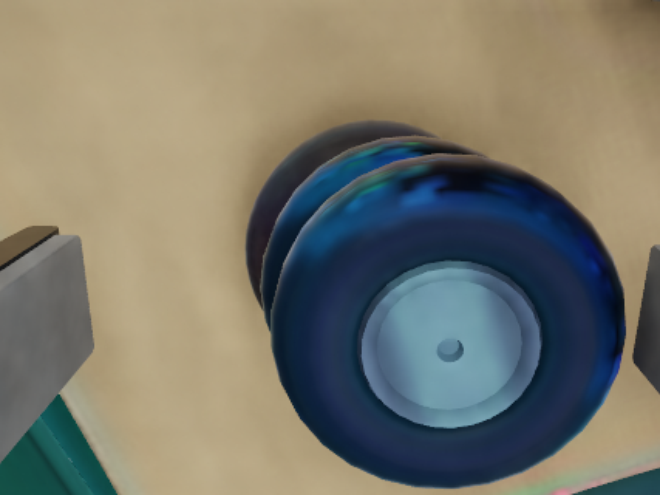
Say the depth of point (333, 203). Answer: 7.6 cm
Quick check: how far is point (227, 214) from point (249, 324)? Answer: 2.2 cm
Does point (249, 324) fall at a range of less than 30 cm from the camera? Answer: Yes
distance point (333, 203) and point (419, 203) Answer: 1.1 cm
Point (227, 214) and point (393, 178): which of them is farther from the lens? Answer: Point (227, 214)
